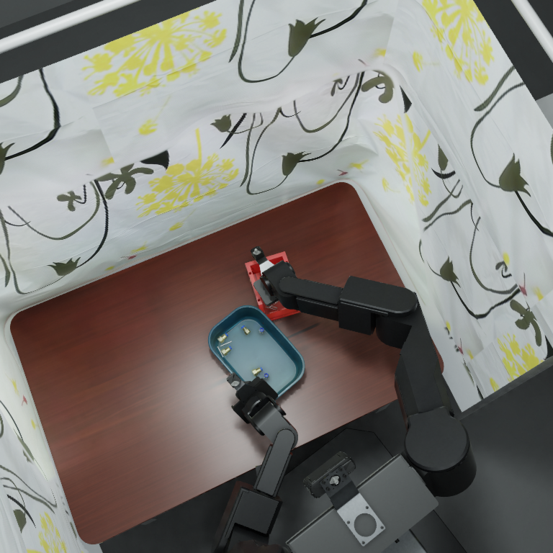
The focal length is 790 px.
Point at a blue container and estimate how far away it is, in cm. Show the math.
Location: (273, 342)
Endpoints: (225, 317), (288, 389)
Apparent span = √((288 - 225)² + (389 - 317)²) = 96 px
Real span ≈ 24.5 cm
Distance = focal length · real span / apparent span = 790 · 24.5 / 96 = 201.6 cm
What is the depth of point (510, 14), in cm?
325.8
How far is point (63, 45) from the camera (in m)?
3.185
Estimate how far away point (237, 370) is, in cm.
202.9
